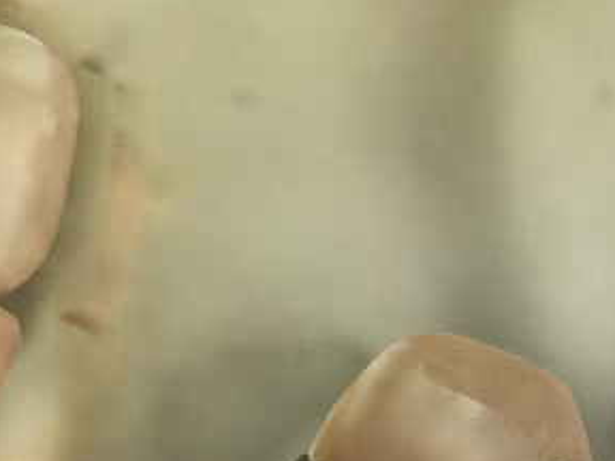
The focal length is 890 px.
Depth reading at the surface at column 139, row 163? Answer in a sentence. Measured from the camera, the surface at column 139, row 163 is 15.0 centimeters away.
Can you measure the surface at column 77, row 325 to the surface at column 321, row 120? Answer in a sentence. A straight line from the surface at column 77, row 325 to the surface at column 321, row 120 would be 5.2 centimeters long.
The surface at column 60, row 274 to the surface at column 88, row 129, how far? Answer in a sentence. The surface at column 60, row 274 and the surface at column 88, row 129 sit about 2.4 centimeters from each other.
